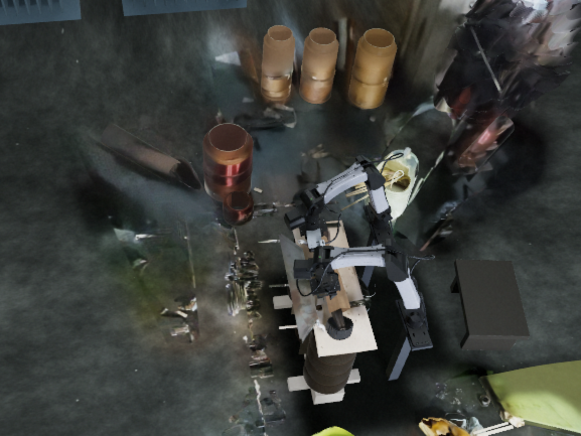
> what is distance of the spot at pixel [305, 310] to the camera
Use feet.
8.6 feet
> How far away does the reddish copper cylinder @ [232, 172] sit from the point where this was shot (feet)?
10.9 feet
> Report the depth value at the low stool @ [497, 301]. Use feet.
10.0 feet
